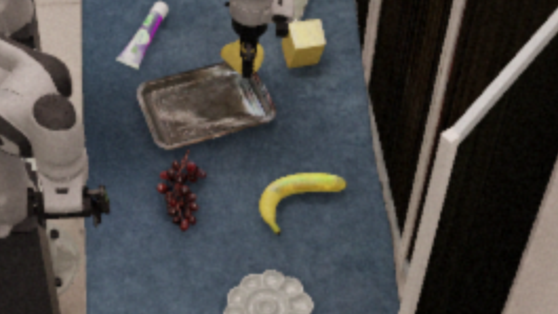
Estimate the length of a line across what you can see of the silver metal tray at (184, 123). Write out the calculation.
Physical span ≈ 27.2 cm
Edges: (145, 119), (265, 86)
Span in the image = √((265 - 145)² + (119 - 86)²) = 124 px
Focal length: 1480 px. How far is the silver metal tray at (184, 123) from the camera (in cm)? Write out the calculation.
Depth = focal length × physical span / span in the image = 1480 × 27.2 / 124 = 324.6 cm
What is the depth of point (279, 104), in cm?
321.7
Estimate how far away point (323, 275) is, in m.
3.024
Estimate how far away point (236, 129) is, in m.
3.158
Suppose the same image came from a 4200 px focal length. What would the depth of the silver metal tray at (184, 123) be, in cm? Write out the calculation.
Depth = focal length × physical span / span in the image = 4200 × 27.2 / 124 = 921.3 cm
